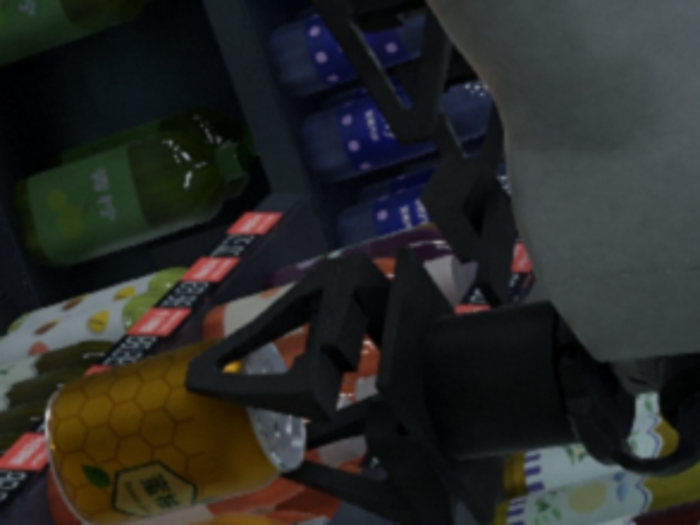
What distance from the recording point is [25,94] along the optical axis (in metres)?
2.333

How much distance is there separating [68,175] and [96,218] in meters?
0.052

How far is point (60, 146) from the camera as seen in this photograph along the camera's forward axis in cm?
237.6

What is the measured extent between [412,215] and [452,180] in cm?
117.8

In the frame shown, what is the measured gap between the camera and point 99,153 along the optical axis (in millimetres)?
2223

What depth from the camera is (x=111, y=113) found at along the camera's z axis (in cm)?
248.4

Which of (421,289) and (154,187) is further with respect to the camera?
(154,187)

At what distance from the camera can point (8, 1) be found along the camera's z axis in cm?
217.4

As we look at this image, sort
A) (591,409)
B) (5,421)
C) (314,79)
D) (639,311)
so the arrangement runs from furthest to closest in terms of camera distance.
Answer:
1. (314,79)
2. (5,421)
3. (591,409)
4. (639,311)

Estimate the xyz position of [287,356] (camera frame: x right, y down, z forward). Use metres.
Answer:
(-0.041, 0.063, 1.557)

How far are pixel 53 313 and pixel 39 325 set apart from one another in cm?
3.9

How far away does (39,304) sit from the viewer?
2.233 m

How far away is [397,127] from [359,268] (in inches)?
4.82

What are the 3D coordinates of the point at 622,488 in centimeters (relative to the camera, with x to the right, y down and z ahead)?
(14.3, 11.8, 122.6)

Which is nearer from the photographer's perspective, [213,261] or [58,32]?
[213,261]

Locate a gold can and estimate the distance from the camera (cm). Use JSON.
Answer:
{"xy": [111, 468], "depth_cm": 94.7}

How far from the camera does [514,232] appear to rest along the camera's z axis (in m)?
0.968

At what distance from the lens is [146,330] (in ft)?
5.528
